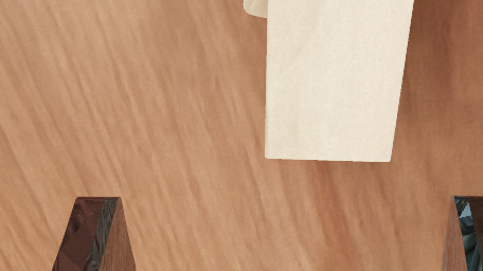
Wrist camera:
Q1. Estimate how far the point at column 224, row 141 sits to the left or right of the gripper tips.
A1. With respect to the gripper tips, the lateral displacement of the point at column 224, row 141 is 21 millimetres to the left.

Q2. From the fingertips, how far forward (along the gripper axis) is the point at column 224, row 141?
A2. In the pointing direction, the distance still to close between the jaws and the point at column 224, row 141 is 73 millimetres.

Q3. how far r the fingers from the point at column 324, row 182
A3. The Euclidean distance from the gripper fingertips to the point at column 324, row 182 is 95 millimetres.

